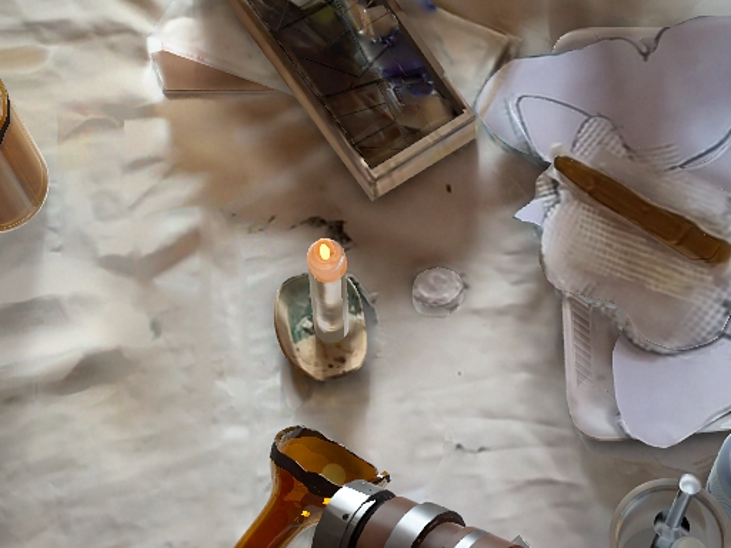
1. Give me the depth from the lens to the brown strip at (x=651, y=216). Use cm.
The brown strip at (x=651, y=216) appears at a camera distance of 141 cm.
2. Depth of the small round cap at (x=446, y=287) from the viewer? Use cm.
From the viewpoint of this photo, the small round cap at (x=446, y=287) is 143 cm away.
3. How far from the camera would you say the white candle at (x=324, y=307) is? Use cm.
Relative to the camera, the white candle at (x=324, y=307) sits at a depth of 134 cm.
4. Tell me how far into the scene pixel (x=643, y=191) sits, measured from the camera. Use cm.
The scene depth at pixel (x=643, y=191) is 142 cm.
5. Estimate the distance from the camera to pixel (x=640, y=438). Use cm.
As far as I can tell, pixel (x=640, y=438) is 137 cm from the camera.
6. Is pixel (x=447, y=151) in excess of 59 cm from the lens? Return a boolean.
true
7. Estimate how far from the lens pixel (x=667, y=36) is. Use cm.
Pixel (x=667, y=36) sits 146 cm from the camera.
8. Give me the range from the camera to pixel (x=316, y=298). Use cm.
Measured from the camera, pixel (x=316, y=298) is 134 cm away.
